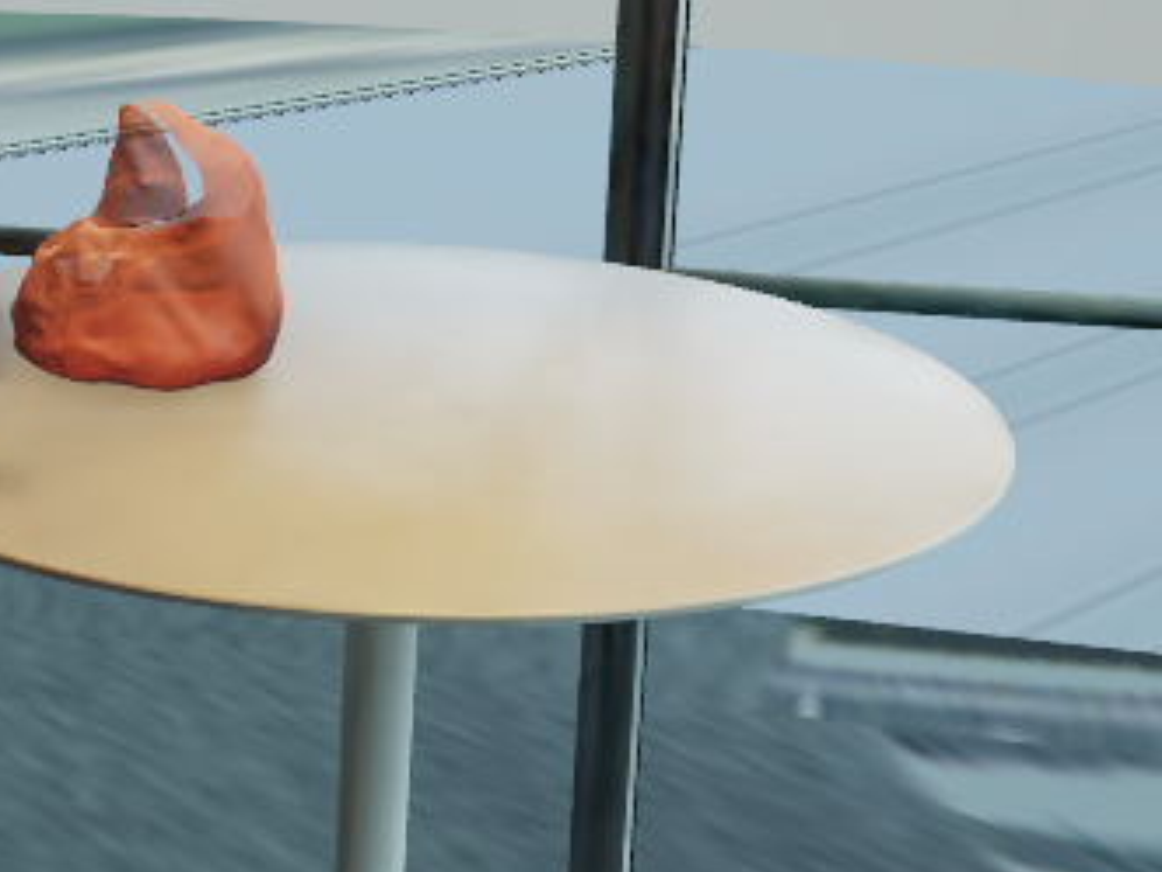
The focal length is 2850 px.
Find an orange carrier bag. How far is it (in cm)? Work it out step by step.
Position in the image: (141, 313)
Opposite edges: (110, 384), (237, 147)
Span in the image = √((237 − 110)² + (384 − 147)²) = 269 px
Physical span ≈ 19.7 cm
Distance = focal length × physical span / span in the image = 2850 × 19.7 / 269 = 208.7 cm
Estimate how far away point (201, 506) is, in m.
1.872
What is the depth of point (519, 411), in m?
2.088
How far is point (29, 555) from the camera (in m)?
1.777
